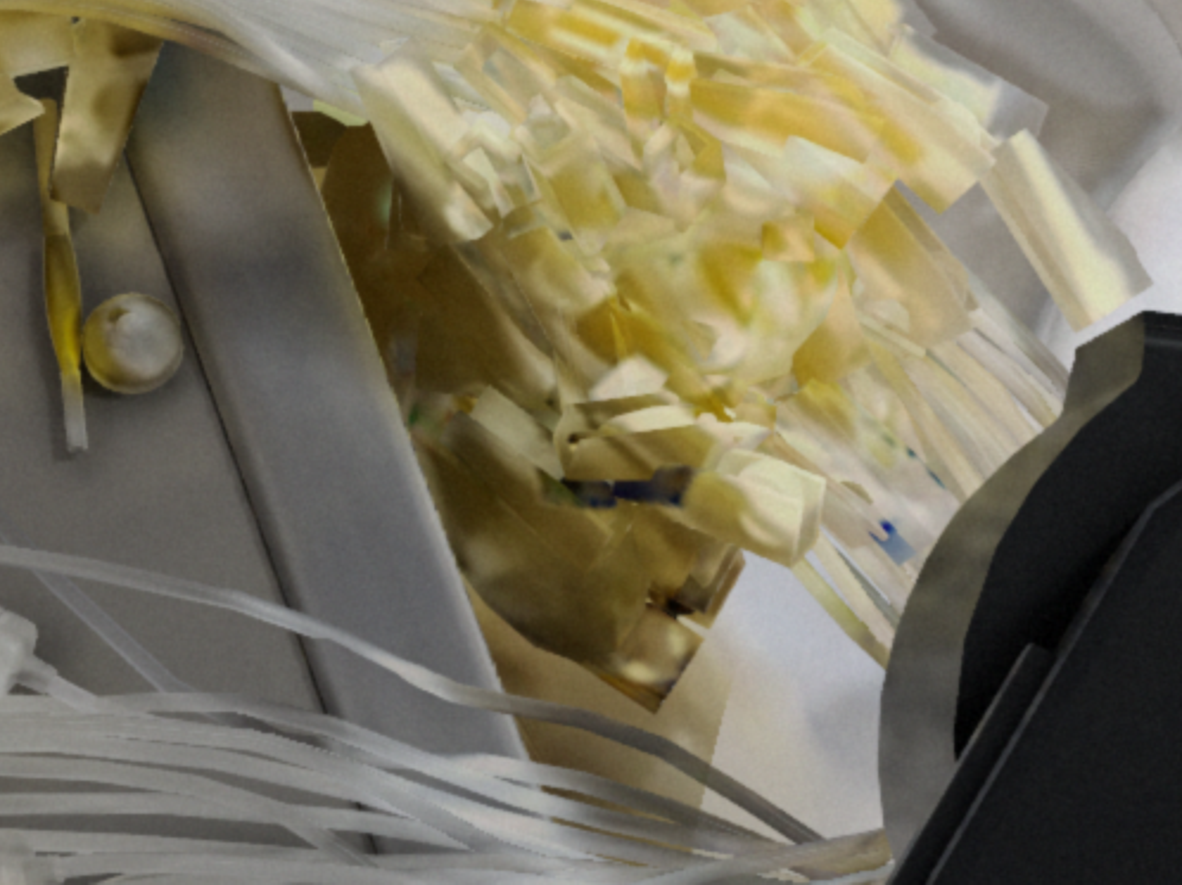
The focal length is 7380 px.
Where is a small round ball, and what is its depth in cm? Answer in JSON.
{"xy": [112, 342], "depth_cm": 124.2}
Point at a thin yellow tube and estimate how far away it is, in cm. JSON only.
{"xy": [53, 283], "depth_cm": 124.7}
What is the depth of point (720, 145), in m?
1.21
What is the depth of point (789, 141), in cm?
121.8
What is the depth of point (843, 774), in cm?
168.5
